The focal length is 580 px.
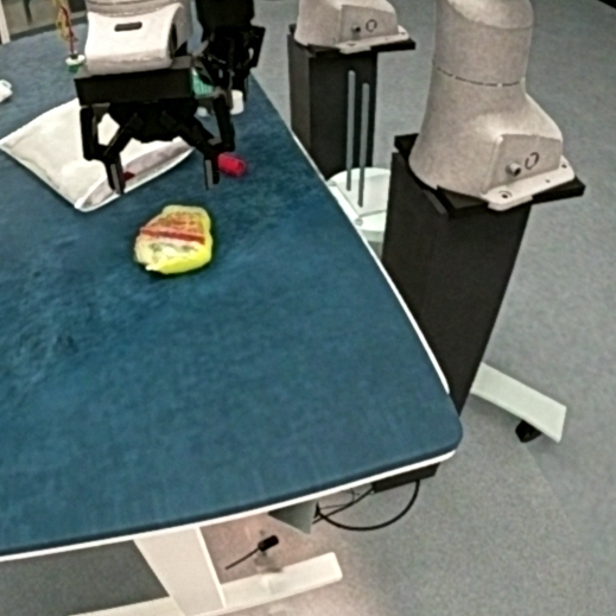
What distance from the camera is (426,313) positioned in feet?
2.57

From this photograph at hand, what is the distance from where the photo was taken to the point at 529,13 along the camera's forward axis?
53.2cm

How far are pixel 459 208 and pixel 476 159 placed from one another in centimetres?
5.9

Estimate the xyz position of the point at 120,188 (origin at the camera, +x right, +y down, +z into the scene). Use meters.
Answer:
(-0.185, -0.120, 0.542)

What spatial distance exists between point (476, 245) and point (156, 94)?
0.46 meters

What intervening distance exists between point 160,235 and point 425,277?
1.142 ft

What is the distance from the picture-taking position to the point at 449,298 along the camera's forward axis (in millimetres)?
774

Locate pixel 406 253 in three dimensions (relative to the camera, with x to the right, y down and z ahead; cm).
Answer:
(13.6, -7.4, 78.3)

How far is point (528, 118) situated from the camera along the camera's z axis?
617 millimetres

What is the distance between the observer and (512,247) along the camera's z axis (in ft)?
2.43

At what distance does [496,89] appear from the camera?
1.882 feet

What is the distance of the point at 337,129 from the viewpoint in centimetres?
111.7

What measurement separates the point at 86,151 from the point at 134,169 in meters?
0.18

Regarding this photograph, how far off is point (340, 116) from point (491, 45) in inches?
23.00

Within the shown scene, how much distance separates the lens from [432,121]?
0.64 metres

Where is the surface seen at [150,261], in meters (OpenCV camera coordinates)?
(-0.158, -0.046, 0.560)

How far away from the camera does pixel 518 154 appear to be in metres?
0.64
